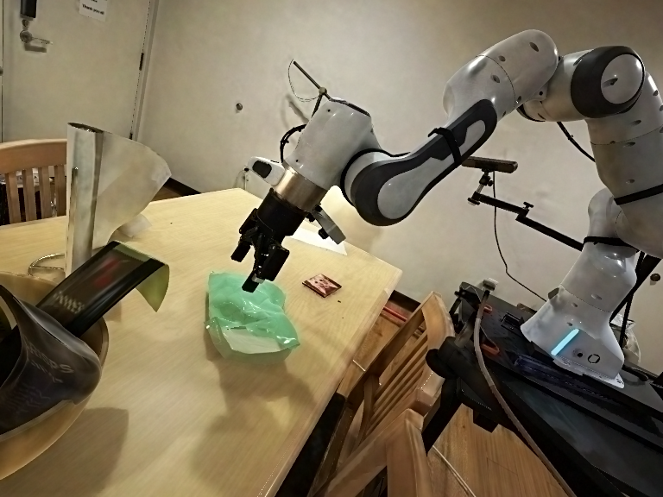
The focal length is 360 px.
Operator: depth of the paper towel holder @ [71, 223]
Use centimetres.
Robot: 59.1 centimetres
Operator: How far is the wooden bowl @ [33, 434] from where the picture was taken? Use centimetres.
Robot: 32.3 centimetres
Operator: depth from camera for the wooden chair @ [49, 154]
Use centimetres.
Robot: 93.7 centimetres
